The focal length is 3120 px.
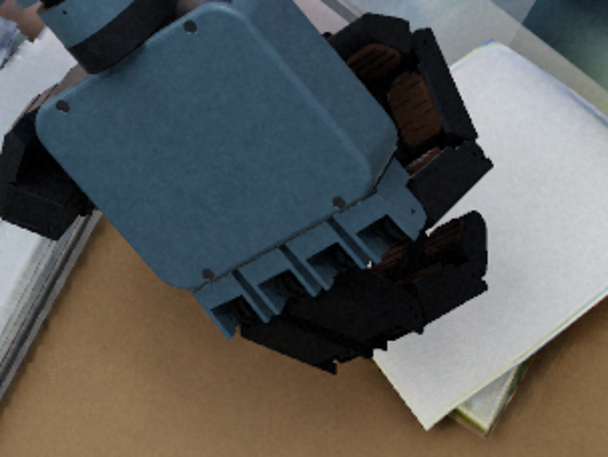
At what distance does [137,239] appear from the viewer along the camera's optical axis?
113.8 centimetres

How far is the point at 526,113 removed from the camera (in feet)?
4.099

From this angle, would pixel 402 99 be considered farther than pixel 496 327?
No

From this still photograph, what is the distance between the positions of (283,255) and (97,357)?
0.166 meters

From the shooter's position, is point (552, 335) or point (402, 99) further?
point (552, 335)

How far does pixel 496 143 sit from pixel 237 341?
131 millimetres

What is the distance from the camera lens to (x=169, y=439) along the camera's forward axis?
124.7 cm

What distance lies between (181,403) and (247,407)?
0.027m

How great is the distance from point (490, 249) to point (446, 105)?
0.379 feet

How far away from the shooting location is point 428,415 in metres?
1.229

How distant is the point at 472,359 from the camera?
1232 millimetres

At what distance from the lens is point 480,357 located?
1.232 metres

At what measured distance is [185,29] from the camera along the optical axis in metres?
1.075

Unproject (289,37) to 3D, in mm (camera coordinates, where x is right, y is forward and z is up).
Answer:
(-5, 1078, 66)

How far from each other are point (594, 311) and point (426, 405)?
0.263ft

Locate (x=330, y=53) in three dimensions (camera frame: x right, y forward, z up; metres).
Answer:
(0.009, 1.091, 0.062)

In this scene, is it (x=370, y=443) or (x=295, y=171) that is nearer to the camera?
(x=295, y=171)

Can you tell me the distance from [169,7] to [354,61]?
3.24 inches

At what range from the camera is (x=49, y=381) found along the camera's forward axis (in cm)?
125.9

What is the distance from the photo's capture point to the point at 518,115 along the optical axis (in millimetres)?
1250

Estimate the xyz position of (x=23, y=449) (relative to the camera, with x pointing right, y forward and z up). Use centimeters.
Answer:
(-11.2, 125.1, -8.9)
